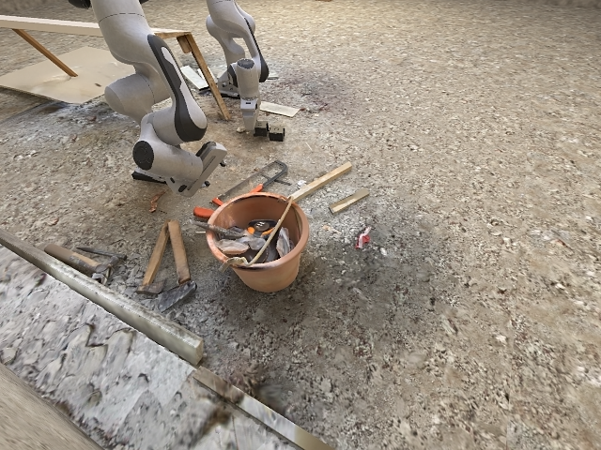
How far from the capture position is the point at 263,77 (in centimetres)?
137.6

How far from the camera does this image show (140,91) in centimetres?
102.9

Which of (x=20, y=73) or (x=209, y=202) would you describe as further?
(x=20, y=73)

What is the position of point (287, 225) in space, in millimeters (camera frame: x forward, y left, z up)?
(966, 39, -1)

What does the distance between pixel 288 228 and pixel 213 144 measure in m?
0.34

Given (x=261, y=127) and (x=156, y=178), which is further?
(x=261, y=127)

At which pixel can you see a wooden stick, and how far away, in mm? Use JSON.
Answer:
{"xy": [300, 192], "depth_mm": 1199}

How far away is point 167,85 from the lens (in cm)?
76.0

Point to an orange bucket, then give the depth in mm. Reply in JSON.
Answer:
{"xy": [246, 207], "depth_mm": 956}

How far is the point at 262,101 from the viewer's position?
1.77 meters

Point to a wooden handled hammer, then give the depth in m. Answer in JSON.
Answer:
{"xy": [85, 262], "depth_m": 0.960}

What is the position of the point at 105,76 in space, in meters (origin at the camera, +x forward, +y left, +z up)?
(1.967, 1.233, 0.942)

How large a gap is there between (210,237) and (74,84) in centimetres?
177.0

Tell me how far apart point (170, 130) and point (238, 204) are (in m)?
0.28

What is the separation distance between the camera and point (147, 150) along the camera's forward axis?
0.76m

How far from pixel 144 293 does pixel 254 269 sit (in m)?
0.40

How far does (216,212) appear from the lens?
35.35 inches

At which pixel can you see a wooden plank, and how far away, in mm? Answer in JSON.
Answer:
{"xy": [37, 23], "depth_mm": 1342}

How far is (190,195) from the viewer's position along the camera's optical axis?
1.00 m

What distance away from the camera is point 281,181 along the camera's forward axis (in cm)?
128.3

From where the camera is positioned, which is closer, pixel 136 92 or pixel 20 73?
pixel 136 92
